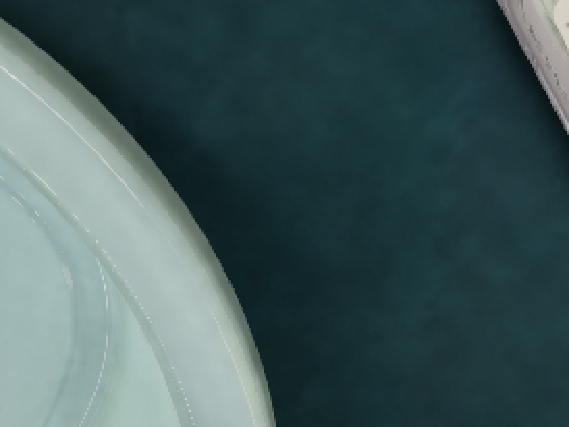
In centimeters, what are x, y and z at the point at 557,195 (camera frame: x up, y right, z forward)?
(0.4, 6.8, 29.5)

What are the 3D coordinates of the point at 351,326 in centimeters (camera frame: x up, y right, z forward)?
(-3.0, 1.8, 30.7)

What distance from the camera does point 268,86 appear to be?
280 millimetres

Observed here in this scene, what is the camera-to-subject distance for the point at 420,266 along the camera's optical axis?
301 mm

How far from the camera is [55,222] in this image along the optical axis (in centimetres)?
28.7

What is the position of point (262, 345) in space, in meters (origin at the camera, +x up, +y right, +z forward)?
(-0.035, -0.006, 0.308)

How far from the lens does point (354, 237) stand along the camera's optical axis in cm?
29.7

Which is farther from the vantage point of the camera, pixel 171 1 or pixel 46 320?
pixel 46 320

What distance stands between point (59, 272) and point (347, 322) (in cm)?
7.7

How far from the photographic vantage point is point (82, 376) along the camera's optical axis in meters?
0.30

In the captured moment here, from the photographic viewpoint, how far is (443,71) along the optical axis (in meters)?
0.28

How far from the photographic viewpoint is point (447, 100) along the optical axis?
284 mm

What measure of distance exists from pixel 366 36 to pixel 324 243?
5.5 centimetres

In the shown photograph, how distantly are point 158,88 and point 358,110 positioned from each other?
4.9cm

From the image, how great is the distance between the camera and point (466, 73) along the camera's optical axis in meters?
0.28

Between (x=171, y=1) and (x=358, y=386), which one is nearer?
(x=171, y=1)

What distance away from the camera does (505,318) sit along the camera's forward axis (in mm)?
308

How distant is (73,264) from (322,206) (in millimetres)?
65

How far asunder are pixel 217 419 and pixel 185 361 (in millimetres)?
14

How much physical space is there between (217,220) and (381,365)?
0.06 meters
